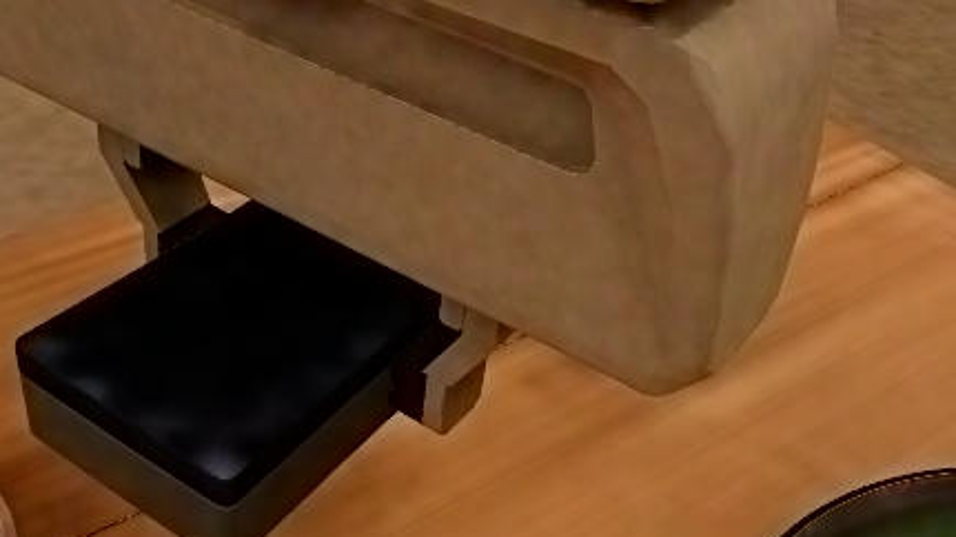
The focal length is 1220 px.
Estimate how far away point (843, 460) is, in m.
0.397
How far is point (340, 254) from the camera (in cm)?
28.9
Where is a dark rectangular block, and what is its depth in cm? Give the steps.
Location: (287, 353)
Opposite edges: (117, 281), (356, 449)
Apparent size = √((356 - 117)² + (449 - 281)²) = 292 px
True size ≈ 6.5 cm
Distance from the camera = focal length · true size / apparent size = 1220 · 6.5 / 292 = 27.2 cm
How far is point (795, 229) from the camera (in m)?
0.218
